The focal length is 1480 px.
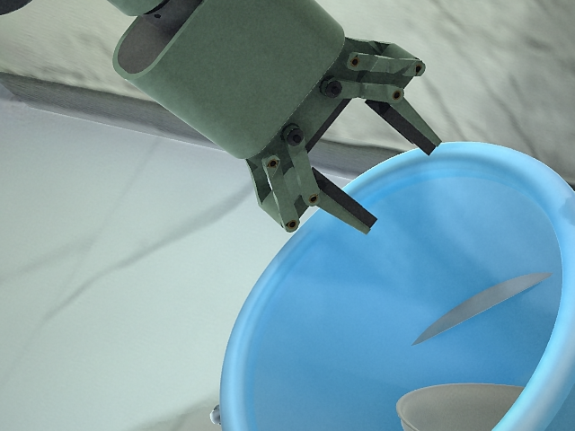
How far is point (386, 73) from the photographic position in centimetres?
86.7

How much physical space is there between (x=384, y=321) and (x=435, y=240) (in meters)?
0.092

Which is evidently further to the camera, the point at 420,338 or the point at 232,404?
the point at 420,338

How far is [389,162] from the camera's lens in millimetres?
1220

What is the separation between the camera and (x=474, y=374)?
136.7cm

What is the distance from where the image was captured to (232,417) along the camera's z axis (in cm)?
117.6

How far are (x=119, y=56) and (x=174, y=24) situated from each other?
4.1 centimetres

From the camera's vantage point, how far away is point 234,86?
2.612 feet

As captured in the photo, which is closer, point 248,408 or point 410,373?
point 248,408

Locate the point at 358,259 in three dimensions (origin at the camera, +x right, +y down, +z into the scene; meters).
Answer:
(0.060, 0.038, 1.261)

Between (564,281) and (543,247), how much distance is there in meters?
0.181

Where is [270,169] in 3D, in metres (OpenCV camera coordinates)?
(-0.009, -0.026, 0.840)

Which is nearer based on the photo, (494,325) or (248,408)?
(248,408)

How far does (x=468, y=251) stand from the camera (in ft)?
4.156

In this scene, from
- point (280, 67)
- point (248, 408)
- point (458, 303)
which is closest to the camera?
point (280, 67)

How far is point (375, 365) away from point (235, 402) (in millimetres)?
173

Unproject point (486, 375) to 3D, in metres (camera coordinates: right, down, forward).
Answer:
(0.185, 0.149, 1.372)

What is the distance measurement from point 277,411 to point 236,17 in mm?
509

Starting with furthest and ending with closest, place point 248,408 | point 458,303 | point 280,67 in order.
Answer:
point 458,303 > point 248,408 > point 280,67

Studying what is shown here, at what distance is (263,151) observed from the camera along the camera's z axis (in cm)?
83.7

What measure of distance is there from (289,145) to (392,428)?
21.45 inches

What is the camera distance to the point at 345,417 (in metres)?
1.281

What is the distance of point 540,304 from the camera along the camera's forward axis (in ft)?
4.290
